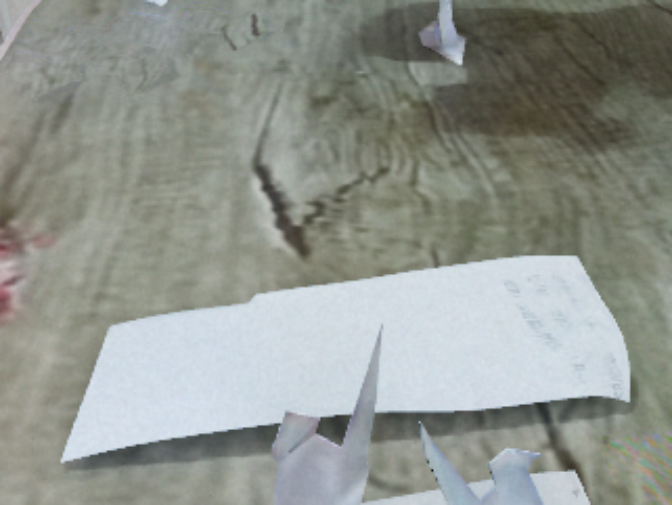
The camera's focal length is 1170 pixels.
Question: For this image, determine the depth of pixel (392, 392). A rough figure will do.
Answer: 12 inches

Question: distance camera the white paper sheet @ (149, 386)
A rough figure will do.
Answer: 13 inches

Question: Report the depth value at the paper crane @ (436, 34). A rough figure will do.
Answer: 22 inches

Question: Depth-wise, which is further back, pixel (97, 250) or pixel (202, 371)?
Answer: Pixel (97, 250)

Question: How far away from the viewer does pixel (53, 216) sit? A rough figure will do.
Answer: 17 inches

